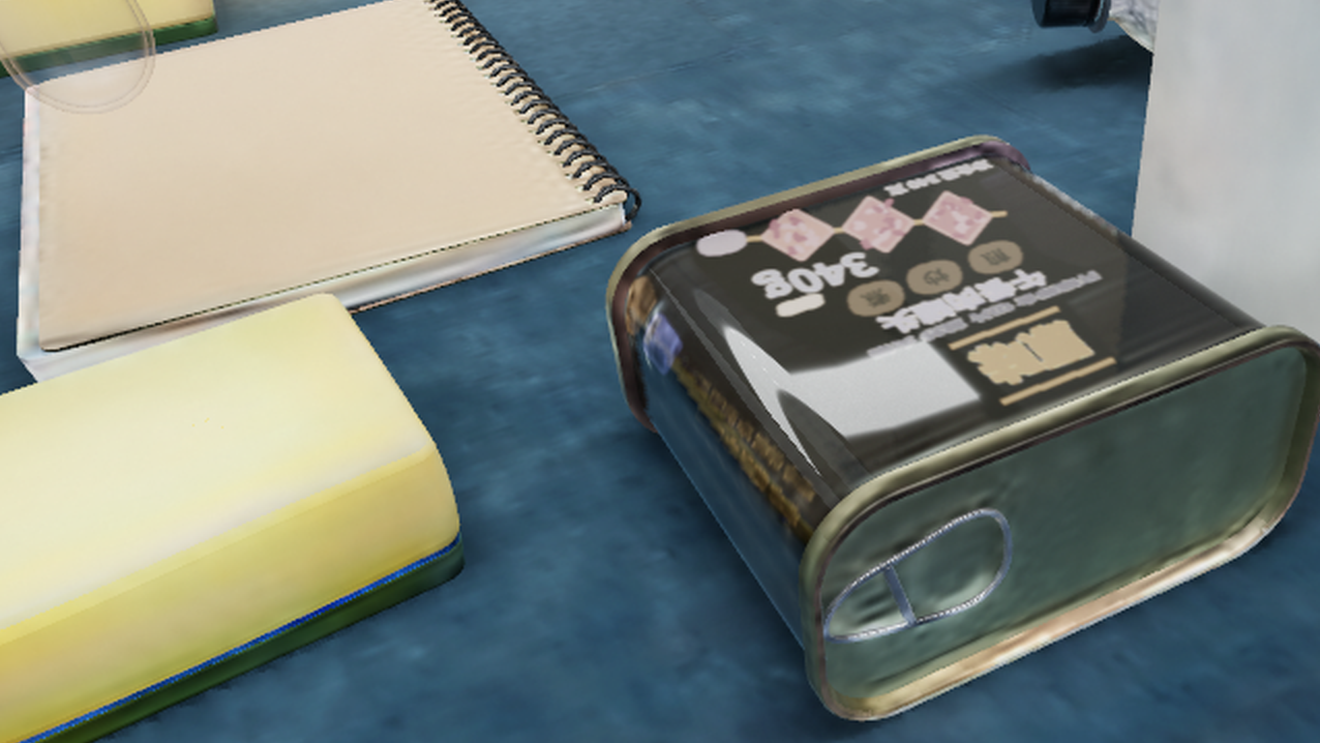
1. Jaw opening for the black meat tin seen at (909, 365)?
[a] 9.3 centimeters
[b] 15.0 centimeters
a
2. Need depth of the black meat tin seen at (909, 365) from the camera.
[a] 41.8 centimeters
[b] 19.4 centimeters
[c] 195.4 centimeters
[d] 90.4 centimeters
b
